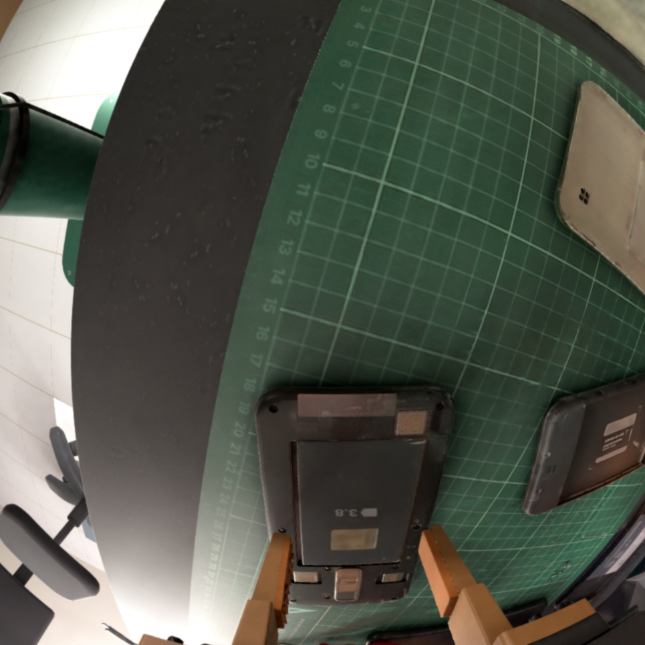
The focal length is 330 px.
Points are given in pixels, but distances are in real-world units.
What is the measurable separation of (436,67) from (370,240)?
0.239ft

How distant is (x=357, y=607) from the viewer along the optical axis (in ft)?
0.49

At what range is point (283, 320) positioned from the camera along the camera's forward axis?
0.11 meters

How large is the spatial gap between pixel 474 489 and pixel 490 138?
5.79 inches

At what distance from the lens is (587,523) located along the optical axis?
139mm

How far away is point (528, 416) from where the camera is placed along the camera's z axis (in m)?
0.12

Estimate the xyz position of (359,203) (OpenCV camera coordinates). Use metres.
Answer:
(0.012, -0.039, 0.102)

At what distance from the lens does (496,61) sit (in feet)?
0.29

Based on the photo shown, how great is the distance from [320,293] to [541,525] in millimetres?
183

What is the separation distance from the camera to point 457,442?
12.1 cm

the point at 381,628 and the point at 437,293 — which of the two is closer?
the point at 437,293

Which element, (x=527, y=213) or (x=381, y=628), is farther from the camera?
(x=381, y=628)

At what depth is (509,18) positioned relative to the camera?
0.08 m

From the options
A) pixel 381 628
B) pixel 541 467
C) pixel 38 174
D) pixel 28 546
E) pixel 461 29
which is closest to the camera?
pixel 461 29

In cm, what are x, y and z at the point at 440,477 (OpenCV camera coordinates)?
(4.7, 6.2, 11.5)

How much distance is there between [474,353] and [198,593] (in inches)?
8.46

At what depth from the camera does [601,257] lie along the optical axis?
10.3 centimetres
